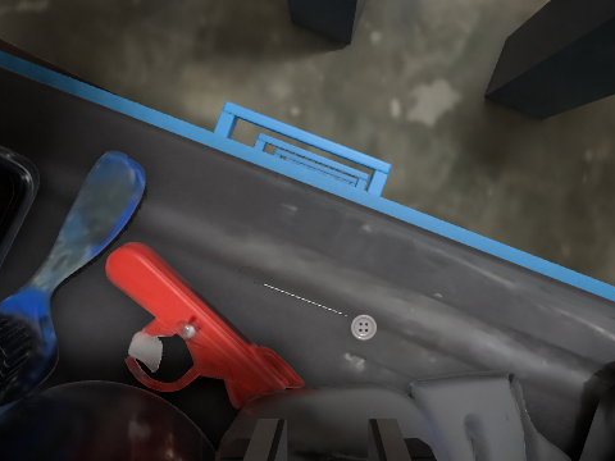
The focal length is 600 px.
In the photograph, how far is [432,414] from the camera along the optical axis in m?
0.253

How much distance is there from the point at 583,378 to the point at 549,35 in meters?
0.863

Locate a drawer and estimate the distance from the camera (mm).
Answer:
(361,177), 601 mm

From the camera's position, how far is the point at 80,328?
0.877 feet

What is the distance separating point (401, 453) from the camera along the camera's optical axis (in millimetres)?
126

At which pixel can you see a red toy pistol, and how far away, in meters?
[141,282], 0.249 meters

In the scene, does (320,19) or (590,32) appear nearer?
(590,32)

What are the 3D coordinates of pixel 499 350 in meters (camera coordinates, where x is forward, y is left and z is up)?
(0.263, -0.085, -0.053)

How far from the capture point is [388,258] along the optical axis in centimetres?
26.5

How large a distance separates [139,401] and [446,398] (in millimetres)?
129

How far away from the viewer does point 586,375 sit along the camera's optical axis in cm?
26.3

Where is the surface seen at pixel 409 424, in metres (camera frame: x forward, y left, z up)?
(0.248, -0.043, -0.081)

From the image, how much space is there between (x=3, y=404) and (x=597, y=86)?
99.6 centimetres

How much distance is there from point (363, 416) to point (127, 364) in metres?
0.102

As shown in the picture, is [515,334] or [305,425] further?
[515,334]

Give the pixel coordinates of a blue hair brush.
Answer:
(14, 359)

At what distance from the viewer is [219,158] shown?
0.869 ft

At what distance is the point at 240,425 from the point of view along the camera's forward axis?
23.9 cm

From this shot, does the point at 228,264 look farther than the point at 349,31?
No

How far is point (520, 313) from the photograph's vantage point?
0.265 metres
